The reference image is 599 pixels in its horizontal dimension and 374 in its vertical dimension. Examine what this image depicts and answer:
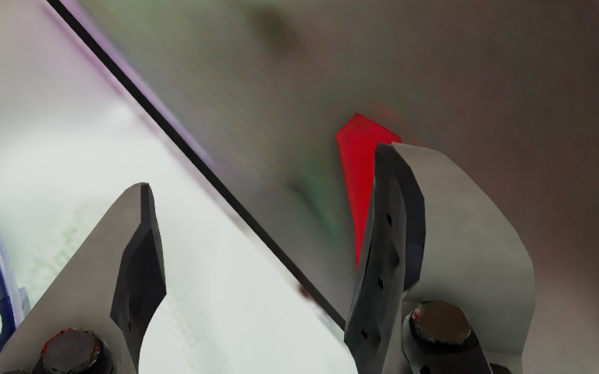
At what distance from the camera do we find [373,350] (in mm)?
119

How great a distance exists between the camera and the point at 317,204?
192mm

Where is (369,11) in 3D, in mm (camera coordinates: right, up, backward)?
(25, 62, -201)

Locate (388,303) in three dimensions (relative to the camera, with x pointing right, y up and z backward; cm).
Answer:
(1.7, -2.2, -10.8)

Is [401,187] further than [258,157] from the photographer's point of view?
No

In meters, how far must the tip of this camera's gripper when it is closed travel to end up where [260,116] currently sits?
0.062

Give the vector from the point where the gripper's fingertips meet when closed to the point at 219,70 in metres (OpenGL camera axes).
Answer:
(-0.017, 0.040, -0.053)

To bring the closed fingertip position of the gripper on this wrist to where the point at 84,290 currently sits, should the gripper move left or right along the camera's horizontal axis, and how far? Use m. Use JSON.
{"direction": "left", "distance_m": 0.027}

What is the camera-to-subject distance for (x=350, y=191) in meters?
0.193

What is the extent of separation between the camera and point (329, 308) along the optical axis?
0.633 ft

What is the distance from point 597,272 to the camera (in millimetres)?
227

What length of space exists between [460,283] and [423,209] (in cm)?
1.2

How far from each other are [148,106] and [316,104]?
2.19 inches

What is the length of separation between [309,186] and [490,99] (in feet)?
0.262

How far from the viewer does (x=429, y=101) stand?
0.678 feet

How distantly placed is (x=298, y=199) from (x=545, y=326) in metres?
0.111

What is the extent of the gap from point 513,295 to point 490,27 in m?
0.159

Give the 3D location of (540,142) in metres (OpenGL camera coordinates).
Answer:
(0.094, 0.017, -0.221)

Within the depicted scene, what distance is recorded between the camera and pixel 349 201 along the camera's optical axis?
19.3 centimetres

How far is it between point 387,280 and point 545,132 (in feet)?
0.475

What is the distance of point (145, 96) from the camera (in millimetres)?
177

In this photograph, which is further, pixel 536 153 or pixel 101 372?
pixel 536 153

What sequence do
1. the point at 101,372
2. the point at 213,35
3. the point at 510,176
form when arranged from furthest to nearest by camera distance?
the point at 510,176, the point at 213,35, the point at 101,372

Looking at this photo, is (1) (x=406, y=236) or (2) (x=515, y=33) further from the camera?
(2) (x=515, y=33)

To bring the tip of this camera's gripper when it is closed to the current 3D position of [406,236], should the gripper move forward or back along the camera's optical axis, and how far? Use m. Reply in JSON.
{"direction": "back", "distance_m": 0.047}

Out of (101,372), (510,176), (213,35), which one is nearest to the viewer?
(101,372)

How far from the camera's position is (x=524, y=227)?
0.217 metres
